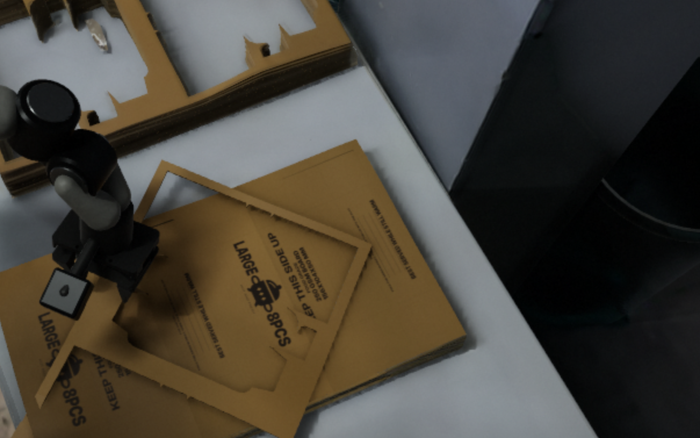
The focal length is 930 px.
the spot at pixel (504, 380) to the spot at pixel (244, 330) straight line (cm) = 31.2
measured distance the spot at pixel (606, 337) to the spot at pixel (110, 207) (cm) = 133.7
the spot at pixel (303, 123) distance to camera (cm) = 125.7
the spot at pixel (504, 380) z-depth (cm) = 113.6
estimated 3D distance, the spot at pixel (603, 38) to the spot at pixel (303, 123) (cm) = 40.5
